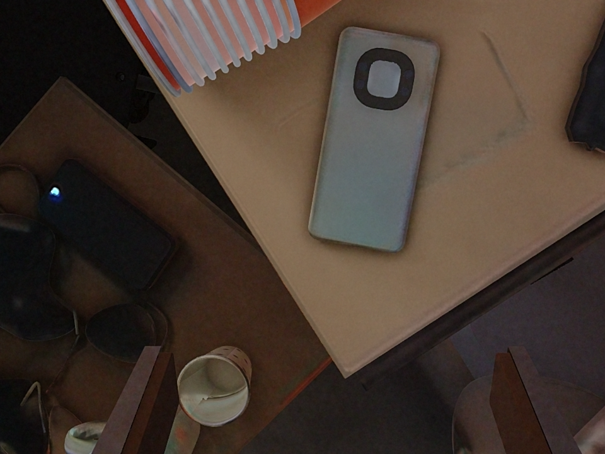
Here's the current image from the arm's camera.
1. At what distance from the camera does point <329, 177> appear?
Roughly 49.4 centimeters
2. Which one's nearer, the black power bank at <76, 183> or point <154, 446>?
Point <154, 446>
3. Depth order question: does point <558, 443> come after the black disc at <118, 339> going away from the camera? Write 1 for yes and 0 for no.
0
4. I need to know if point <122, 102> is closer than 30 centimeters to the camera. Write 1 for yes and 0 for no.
0
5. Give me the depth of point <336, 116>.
Roughly 48.7 centimeters
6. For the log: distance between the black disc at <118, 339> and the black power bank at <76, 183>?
Roughly 17.3 centimeters
